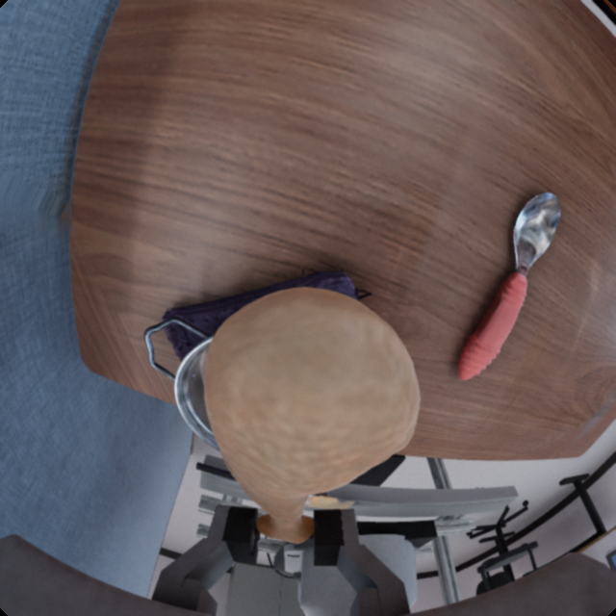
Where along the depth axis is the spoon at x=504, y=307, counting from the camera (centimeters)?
Roughly 14.3 centimeters
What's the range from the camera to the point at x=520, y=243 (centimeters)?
Roughly 13.6 centimeters
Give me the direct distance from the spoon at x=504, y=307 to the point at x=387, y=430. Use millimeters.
Roughly 138 millimeters
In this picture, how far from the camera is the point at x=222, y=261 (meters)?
Roughly 0.151 meters
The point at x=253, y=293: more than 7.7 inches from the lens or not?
No
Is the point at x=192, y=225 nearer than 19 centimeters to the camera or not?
Yes
